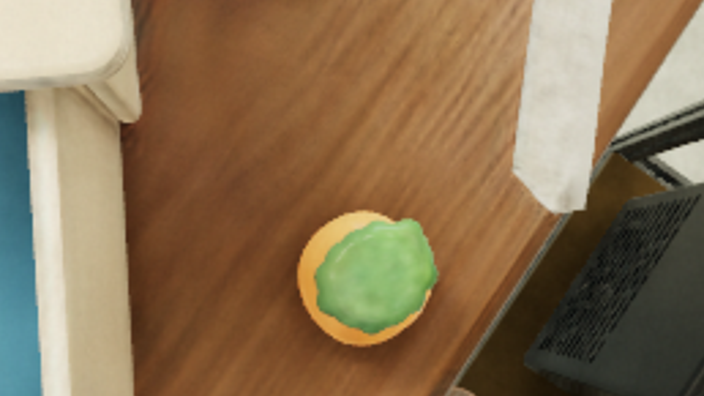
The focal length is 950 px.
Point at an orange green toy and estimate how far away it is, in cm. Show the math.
Location: (347, 260)
Edges: (338, 217), (396, 333)
Span in the image = √((396 - 338)² + (333 - 217)²) = 130 px
Actual span ≈ 3.6 cm
Depth = focal length · actual span / span in the image = 950 · 3.6 / 130 = 26.3 cm
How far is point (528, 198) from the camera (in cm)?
28.4
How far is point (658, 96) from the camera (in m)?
0.941
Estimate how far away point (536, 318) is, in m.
0.784
